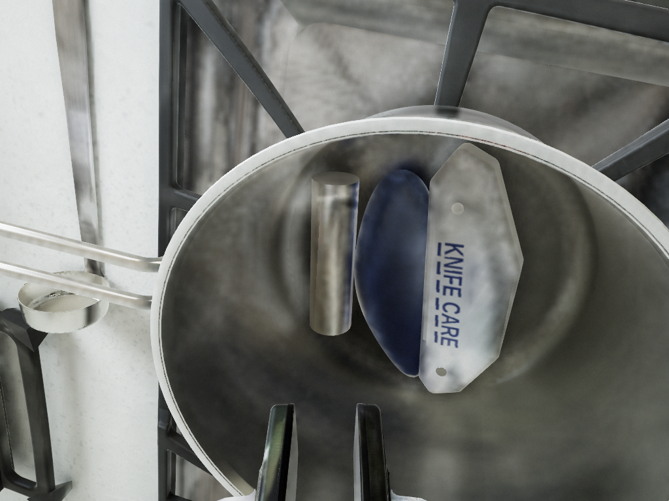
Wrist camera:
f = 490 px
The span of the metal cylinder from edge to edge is 2.1 centimeters.
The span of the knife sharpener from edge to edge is 8.1 centimeters.
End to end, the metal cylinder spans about 8.3 centimeters.
